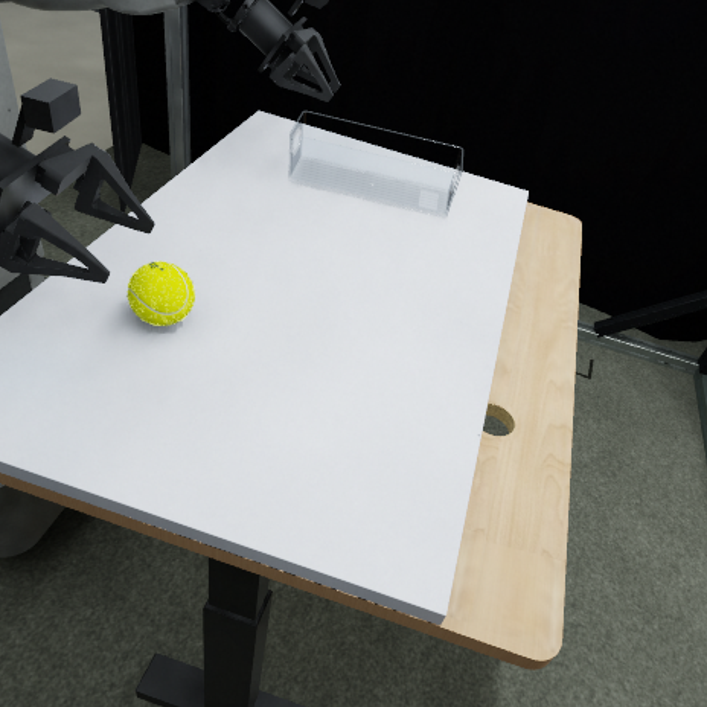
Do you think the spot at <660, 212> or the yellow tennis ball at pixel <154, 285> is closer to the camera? the yellow tennis ball at pixel <154, 285>
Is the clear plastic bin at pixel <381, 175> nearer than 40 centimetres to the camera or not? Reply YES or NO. NO
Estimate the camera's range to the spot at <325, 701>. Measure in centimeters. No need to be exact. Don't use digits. one hundred five centimetres
